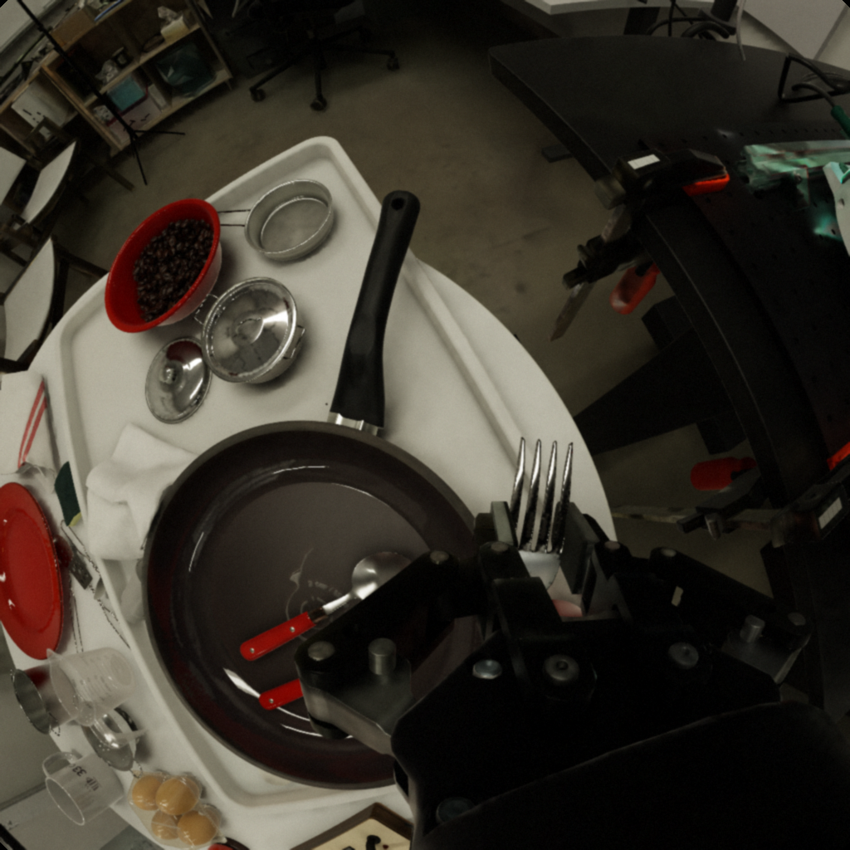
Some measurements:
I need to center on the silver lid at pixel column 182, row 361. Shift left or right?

Left.

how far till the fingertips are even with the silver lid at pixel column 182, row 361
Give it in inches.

Approximately 7.9 in.

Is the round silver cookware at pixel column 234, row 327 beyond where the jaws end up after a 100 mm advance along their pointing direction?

Yes.

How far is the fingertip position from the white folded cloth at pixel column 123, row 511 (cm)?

Approximately 35.9 cm.

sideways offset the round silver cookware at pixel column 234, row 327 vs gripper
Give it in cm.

22.5 cm to the left.

